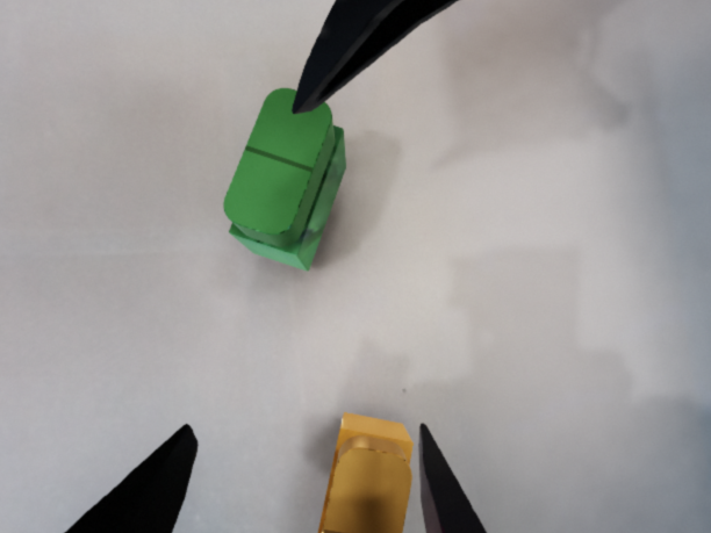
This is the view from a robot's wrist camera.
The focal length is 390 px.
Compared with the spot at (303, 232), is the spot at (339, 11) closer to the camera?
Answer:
yes
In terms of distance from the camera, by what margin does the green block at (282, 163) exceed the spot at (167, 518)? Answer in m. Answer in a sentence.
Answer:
The extra depth of the green block at (282, 163) over the spot at (167, 518) is 0.057 m.
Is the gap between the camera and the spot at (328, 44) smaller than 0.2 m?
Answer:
yes
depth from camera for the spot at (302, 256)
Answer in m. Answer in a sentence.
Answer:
The spot at (302, 256) sits 0.181 m from the camera.
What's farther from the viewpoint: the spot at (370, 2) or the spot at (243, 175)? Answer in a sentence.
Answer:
Out of the spot at (370, 2) and the spot at (243, 175), the one further from the camera is the spot at (243, 175).
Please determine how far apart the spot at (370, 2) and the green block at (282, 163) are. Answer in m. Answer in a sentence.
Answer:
The green block at (282, 163) lies at a distance from the spot at (370, 2) of about 0.079 m.
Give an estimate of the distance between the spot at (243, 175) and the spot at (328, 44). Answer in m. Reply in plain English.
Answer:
Straight-line distance, the spot at (243, 175) to the spot at (328, 44): 0.072 m.
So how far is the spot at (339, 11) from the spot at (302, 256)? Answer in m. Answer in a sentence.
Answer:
A straight line from the spot at (339, 11) to the spot at (302, 256) would be 0.106 m long.
